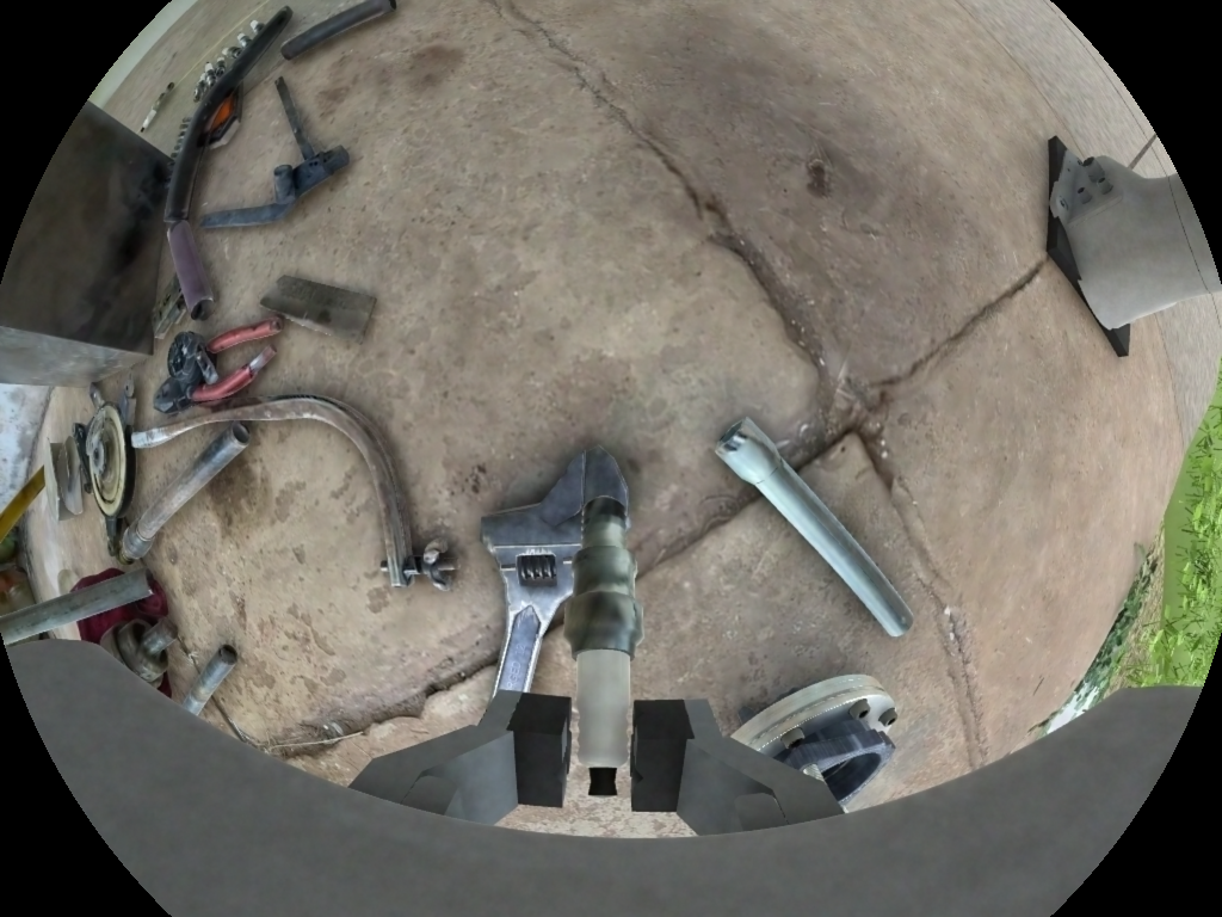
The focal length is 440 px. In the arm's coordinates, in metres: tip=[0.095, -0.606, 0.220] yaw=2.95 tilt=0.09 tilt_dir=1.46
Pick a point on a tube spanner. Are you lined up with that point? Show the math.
Tube spanner: at (746, 445)
Where the gripper would land: (611, 546)
Offset right in the image ≈ 0.070 m
Offset up in the image ≈ 0.056 m
Image right, in the arm's axes = (cos(yaw), sin(yaw)) = (cos(2.95), sin(2.95)) = (-0.982, 0.190)
Image up, in the arm's axes = (-sin(yaw), cos(yaw)) = (-0.190, -0.982)
Move = offset right * image right + offset up * image up = 0.070 * (-0.982, 0.190) + 0.056 * (-0.190, -0.982) = (-0.079, -0.042) m
Goal = tip + move = (0.095, -0.606) + (-0.079, -0.042) = (0.016, -0.648) m
Distance to move = sqrt((-0.079)^2 + (-0.042)^2) = 0.089 m
Lined up (within 0.02 m)? 0.089 >= 0.02, so no
